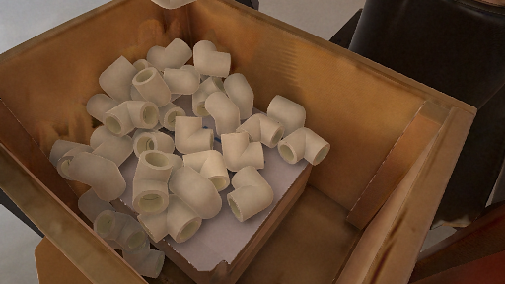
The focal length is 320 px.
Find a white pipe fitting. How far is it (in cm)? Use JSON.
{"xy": [160, 93], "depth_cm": 39.5}
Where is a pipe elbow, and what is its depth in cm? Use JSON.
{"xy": [258, 131], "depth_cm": 40.2}
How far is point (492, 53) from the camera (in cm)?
42.9
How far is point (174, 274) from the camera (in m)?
0.43
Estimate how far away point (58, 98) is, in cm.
37.3
